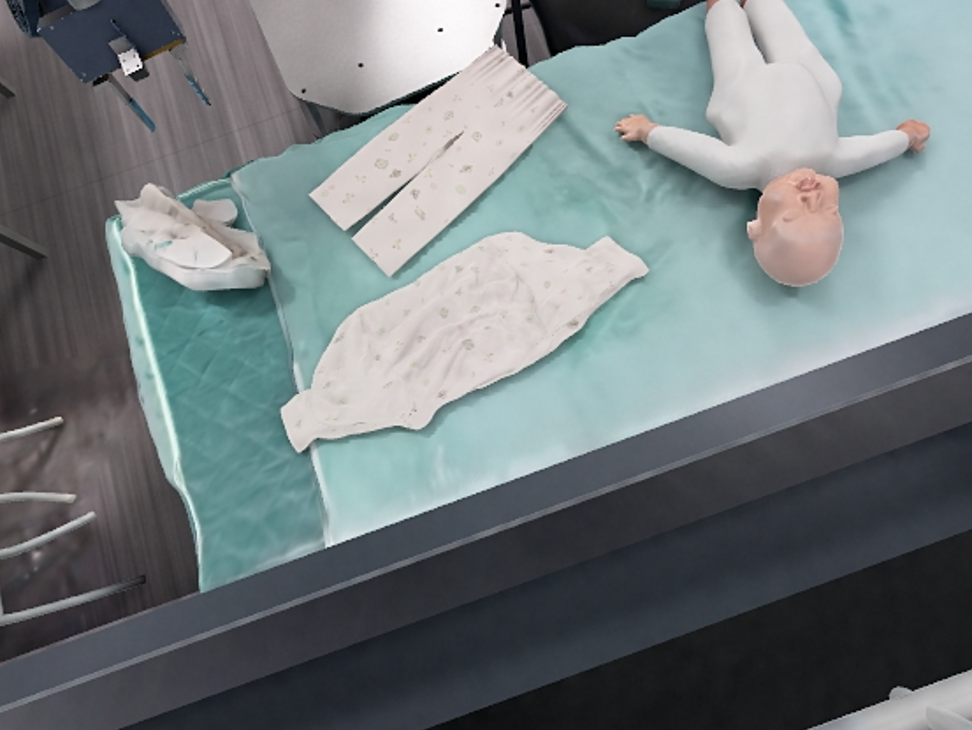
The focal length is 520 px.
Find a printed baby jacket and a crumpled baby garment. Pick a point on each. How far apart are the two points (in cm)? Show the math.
Printed baby jacket: pixel (461, 347), depth ≈ 73.7 cm
Crumpled baby garment: pixel (146, 224), depth ≈ 74.7 cm
Offset across the image ≈ 48.6 cm
Depth offset = 74.7 - 73.7 = 1.0 cm
Straight-line distance = √(offset across the image² + depth offset²) = √(48.6² + 1.0²) = 48.6 cm
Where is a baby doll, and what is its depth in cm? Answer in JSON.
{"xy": [798, 111], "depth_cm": 67.0}
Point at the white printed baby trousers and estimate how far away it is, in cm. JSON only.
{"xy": [487, 97], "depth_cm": 80.9}
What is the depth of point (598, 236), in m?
0.77
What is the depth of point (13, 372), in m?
1.50
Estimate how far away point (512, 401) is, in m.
0.73
